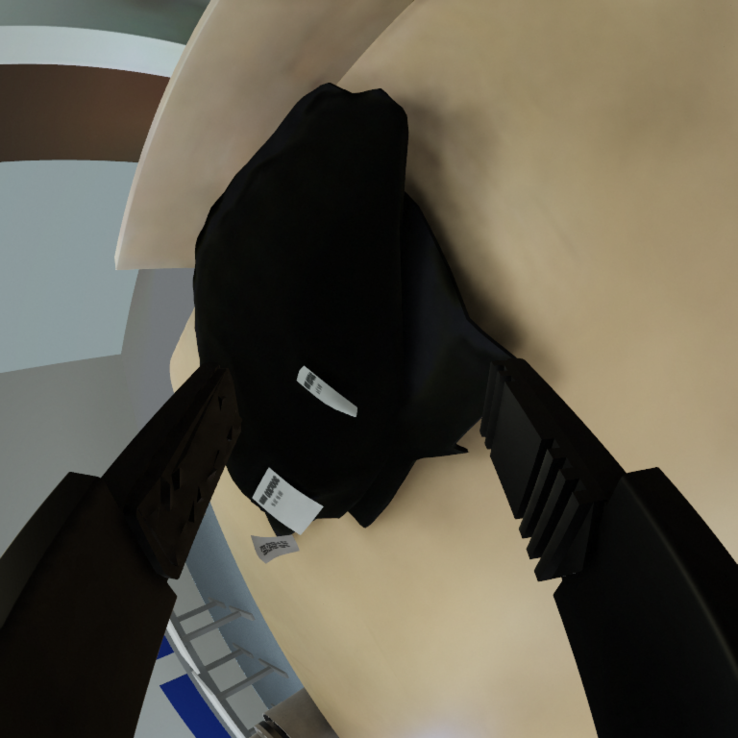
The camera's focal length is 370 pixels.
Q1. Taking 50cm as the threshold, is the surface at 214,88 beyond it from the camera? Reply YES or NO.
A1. NO.

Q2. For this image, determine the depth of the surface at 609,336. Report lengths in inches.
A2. 5.9

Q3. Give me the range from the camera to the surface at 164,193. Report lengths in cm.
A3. 38.8

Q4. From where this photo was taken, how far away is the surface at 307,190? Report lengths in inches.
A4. 7.3

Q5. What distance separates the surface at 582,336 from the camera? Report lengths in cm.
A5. 16.0

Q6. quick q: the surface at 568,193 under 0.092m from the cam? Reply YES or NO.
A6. NO.

